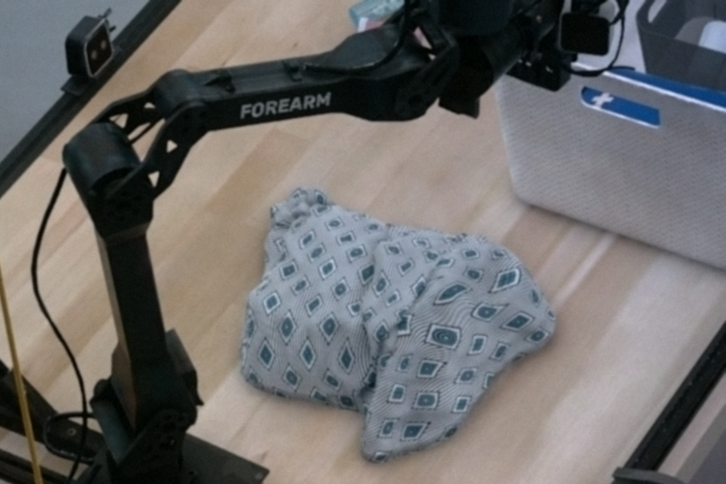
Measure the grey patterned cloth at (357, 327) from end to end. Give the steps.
Physical size ~ 23.7 cm
Opposite edges: (248, 295), (499, 370)
Apparent size = sqrt((499 - 248)**2 + (370 - 295)**2) = 262 px
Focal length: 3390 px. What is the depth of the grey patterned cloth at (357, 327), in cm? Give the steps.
Distance from the camera = focal length * physical size / apparent size = 3390 * 23.7 / 262 = 306.7 cm
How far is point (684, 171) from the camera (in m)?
3.043
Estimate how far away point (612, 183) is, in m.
3.111
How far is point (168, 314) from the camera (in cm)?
315.4
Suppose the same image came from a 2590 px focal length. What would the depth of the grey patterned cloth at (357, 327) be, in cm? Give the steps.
Distance from the camera = focal length * physical size / apparent size = 2590 * 23.7 / 262 = 234.3 cm
